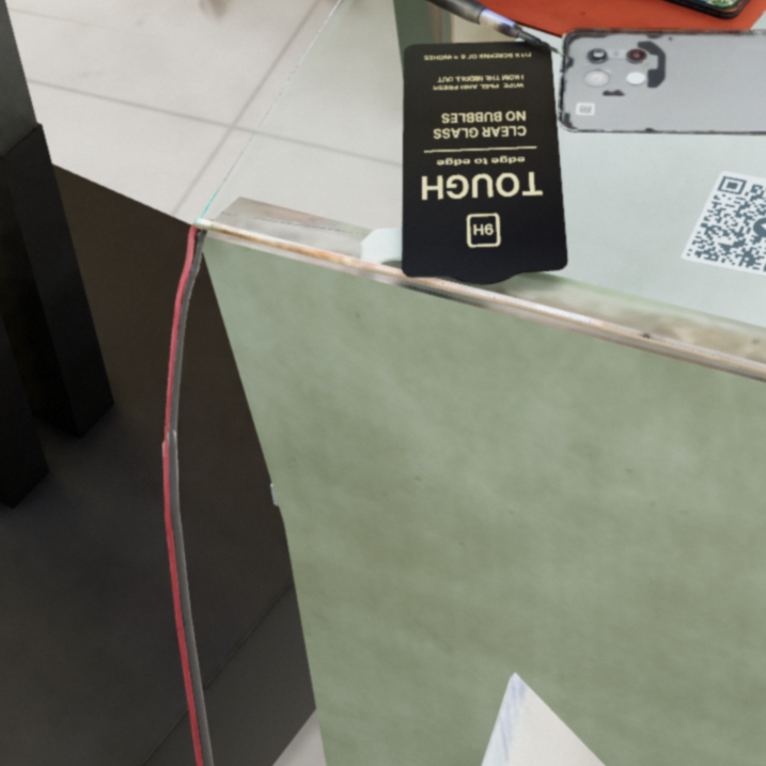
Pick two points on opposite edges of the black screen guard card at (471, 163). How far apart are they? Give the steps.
Physical span ≈ 7.1 cm
Endpoints: (402, 165), (559, 161)
Span in pixels = sqrt((559 - 402)^2 + (165 - 161)^2) = 157 px
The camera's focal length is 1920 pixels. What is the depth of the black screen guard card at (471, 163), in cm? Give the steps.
Distance from the camera = focal length * physical span / span in pixels = 1920 * 7.1 / 157 = 86.8 cm
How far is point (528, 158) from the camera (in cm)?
86.3
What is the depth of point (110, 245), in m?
1.957
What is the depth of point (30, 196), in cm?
157.8
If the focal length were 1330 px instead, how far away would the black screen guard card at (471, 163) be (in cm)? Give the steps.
Distance from the camera = focal length * physical span / span in pixels = 1330 * 7.1 / 157 = 60.1 cm
